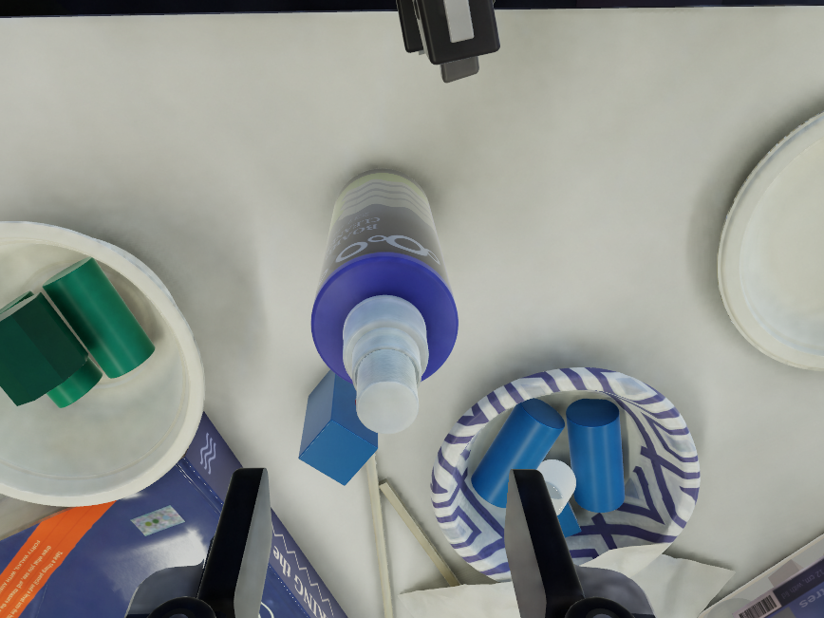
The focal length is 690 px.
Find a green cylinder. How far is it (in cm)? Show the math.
Position in the image: (119, 340)
Edges: (65, 268), (134, 368)
Size in the image = sqrt((134 - 65)^2 + (368 - 268)^2) = 121 px
True size ≈ 6.2 cm
Distance = focal length * true size / size in the image = 690 * 6.2 / 121 = 35.4 cm
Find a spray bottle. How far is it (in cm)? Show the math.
Position in the image: (378, 265)
Edges: (317, 286), (458, 316)
Size in the image = sqrt((458 - 317)^2 + (316 - 286)^2) = 144 px
True size ≈ 4.9 cm
Distance = focal length * true size / size in the image = 690 * 4.9 / 144 = 23.5 cm
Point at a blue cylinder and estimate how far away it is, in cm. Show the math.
Position in the image: (596, 446)
Edges: (591, 398), (599, 512)
Size in the image = sqrt((599 - 591)^2 + (512 - 398)^2) = 114 px
True size ≈ 6.6 cm
Distance = focal length * true size / size in the image = 690 * 6.6 / 114 = 39.9 cm
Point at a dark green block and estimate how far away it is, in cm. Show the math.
Position in the image: (27, 346)
Edges: (0, 314), (55, 386)
Size in the image = sqrt((55 - 0)^2 + (386 - 314)^2) = 91 px
True size ≈ 4.6 cm
Distance = focal length * true size / size in the image = 690 * 4.6 / 91 = 34.9 cm
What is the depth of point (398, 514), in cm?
43.9
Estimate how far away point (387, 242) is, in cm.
24.2
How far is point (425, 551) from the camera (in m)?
0.444
